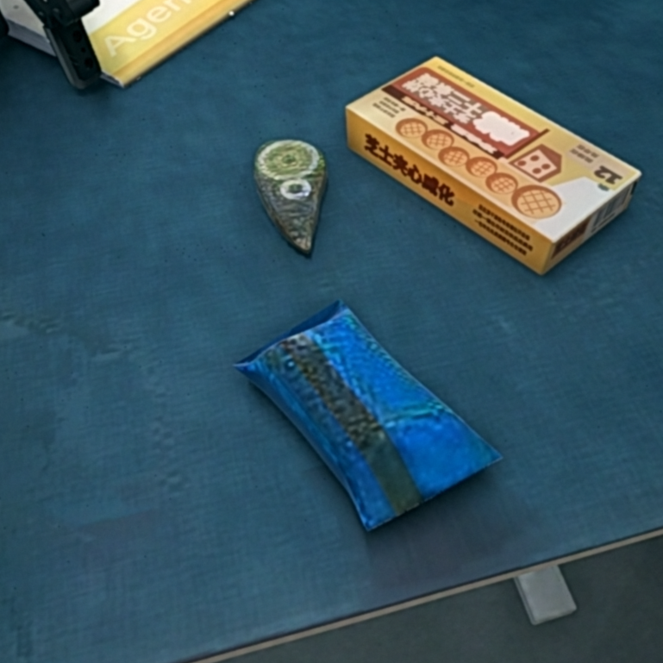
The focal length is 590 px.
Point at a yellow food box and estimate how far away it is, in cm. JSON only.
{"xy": [480, 135], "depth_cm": 32.4}
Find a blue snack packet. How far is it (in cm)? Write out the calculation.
Position in the image: (406, 463)
Edge pixels: (317, 452), (411, 375)
Apparent span = sqrt((411 - 317)^2 + (452 - 375)^2) = 122 px
Actual span ≈ 4.8 cm
Distance = focal length * actual span / apparent span = 590 * 4.8 / 122 = 23.2 cm
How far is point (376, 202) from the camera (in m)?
0.331
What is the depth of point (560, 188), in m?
0.303
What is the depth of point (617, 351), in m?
0.280
